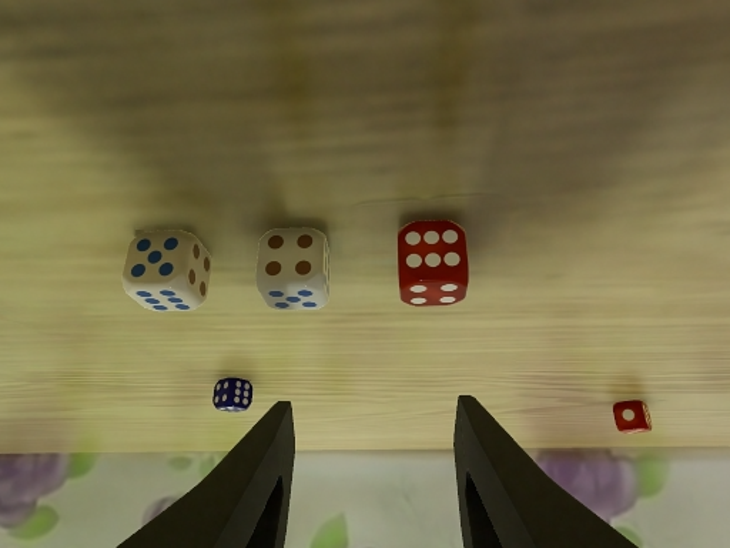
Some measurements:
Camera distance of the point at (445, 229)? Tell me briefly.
104 millimetres from the camera.

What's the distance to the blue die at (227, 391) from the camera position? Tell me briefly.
216 millimetres or so.

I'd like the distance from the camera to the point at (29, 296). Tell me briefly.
Somewhere near 143 millimetres.

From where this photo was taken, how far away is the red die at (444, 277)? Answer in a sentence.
That's 100 millimetres.

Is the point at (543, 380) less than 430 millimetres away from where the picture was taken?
Yes

